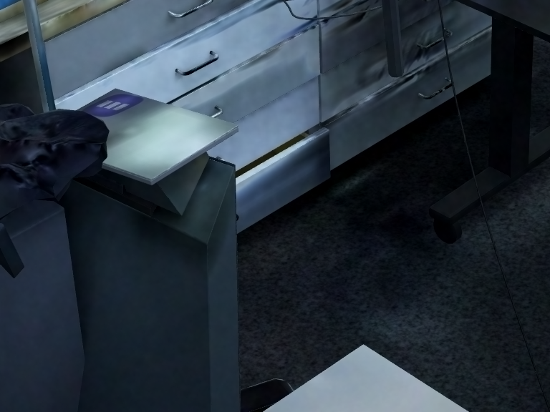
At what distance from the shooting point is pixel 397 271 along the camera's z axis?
4.34 meters

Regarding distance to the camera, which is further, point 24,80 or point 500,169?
point 500,169

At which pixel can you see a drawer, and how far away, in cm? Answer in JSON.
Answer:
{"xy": [259, 86], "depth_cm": 418.0}

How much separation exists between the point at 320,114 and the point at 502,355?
2.498 feet

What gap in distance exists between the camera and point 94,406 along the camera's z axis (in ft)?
11.65

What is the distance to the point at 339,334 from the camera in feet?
13.66

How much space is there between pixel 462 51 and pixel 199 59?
955mm

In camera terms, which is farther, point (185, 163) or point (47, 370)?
point (47, 370)

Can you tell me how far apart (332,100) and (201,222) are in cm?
117.2

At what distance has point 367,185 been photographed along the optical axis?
15.161 ft

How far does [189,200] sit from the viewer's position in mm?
3349

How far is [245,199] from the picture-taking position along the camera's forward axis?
4277mm

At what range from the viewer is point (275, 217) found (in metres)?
4.54

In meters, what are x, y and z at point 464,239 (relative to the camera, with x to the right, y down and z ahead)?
(0.462, 0.083, 4.421)

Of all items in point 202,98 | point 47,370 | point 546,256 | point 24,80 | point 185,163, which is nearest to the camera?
point 185,163

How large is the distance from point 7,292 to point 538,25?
4.131 feet

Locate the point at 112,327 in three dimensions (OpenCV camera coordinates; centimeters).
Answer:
(-31.0, 23.2, 346.4)

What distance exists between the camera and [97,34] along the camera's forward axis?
376.1 cm
